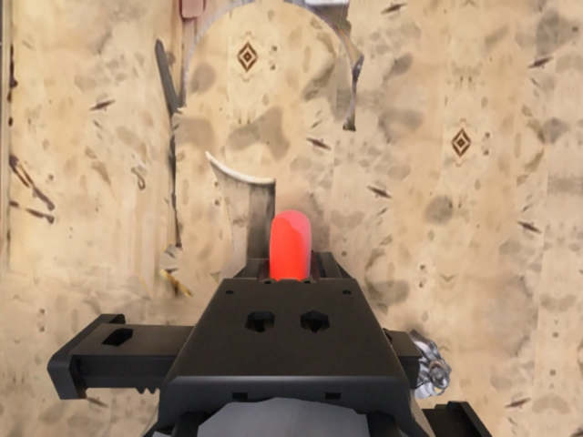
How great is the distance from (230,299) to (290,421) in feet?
0.078

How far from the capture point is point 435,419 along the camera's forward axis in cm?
6.1

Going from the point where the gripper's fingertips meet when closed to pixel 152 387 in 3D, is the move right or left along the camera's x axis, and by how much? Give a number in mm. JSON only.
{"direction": "left", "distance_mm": 31}

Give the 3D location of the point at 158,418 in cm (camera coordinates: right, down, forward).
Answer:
(-1.9, 2.9, 3.2)

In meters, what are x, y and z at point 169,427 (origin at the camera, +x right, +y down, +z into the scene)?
(-0.018, 0.031, 0.033)

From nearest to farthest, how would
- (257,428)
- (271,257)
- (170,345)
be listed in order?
(257,428), (170,345), (271,257)

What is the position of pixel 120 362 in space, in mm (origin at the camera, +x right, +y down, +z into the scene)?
(-37, 31, 48)

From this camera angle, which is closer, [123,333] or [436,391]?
[123,333]

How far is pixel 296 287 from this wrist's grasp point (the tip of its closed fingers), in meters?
0.087

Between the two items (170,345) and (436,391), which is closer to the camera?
(170,345)

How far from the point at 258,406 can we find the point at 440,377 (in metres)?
0.119

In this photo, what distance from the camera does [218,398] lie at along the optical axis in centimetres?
3.1

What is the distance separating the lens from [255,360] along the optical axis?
0.107 feet

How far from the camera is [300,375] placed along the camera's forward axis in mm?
31

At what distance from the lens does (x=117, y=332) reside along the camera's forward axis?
53 mm

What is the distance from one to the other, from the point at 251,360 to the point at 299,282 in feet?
0.073

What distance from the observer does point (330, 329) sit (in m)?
0.039

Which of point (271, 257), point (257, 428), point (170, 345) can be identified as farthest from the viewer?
point (271, 257)

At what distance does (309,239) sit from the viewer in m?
0.120

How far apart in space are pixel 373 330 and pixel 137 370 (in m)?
0.050

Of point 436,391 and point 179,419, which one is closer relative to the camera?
point 179,419

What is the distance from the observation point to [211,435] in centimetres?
2.8

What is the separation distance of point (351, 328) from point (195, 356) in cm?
2.6

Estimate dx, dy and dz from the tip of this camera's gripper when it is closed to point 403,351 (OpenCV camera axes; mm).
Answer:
(25, 6, -90)

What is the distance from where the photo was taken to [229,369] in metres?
0.031
